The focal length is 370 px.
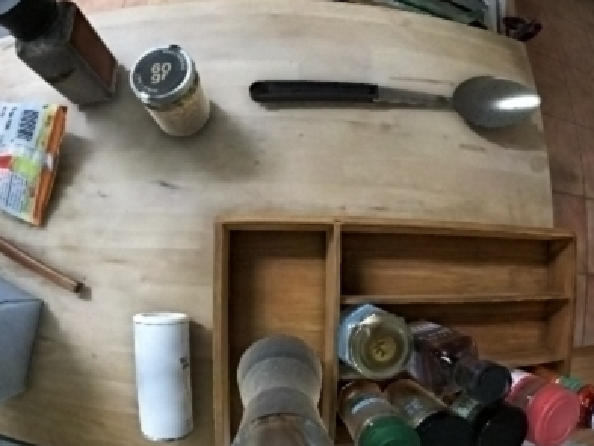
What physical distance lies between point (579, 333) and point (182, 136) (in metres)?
1.820

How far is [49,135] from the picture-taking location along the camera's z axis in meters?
0.300

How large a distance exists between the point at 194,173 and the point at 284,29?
0.623 ft

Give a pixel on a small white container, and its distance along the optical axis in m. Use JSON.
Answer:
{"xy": [168, 393], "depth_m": 0.265}

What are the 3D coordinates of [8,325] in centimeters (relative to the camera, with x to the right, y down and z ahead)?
(-27.2, 8.9, 25.7)

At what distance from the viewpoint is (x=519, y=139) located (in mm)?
371

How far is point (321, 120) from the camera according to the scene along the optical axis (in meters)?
0.355

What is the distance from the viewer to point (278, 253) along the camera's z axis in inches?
12.83

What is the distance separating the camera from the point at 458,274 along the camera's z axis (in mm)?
335

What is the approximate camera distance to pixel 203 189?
1.108ft

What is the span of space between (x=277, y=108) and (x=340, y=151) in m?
0.077

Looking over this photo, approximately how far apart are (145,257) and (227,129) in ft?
0.484

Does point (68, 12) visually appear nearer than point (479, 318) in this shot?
Yes

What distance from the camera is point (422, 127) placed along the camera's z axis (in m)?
0.362

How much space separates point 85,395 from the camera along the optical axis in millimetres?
301

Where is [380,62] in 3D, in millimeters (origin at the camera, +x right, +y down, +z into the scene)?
(92, -177, 369)

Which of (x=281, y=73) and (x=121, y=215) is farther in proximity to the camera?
(x=281, y=73)

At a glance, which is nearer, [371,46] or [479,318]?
[479,318]
